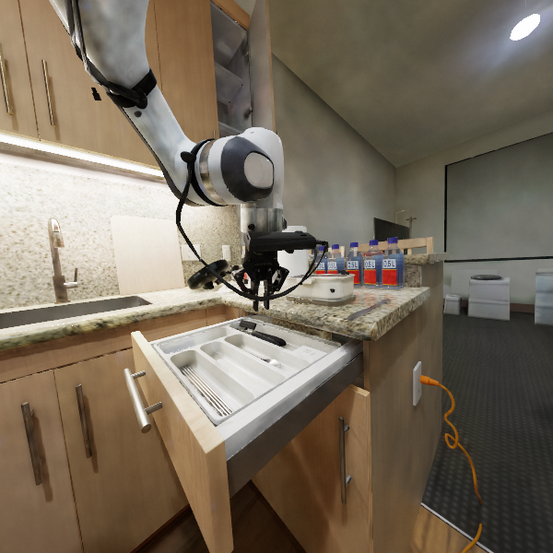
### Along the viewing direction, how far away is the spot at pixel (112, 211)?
1007 mm.

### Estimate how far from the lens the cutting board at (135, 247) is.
1044 mm.

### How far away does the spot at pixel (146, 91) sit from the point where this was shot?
258 mm.

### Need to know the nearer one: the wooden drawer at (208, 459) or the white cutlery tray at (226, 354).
The wooden drawer.

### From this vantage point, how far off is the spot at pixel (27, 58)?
648 mm.

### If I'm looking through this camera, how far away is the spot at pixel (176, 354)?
445 mm.

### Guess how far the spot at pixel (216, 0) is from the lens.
1060 mm.

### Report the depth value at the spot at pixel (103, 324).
527 mm.

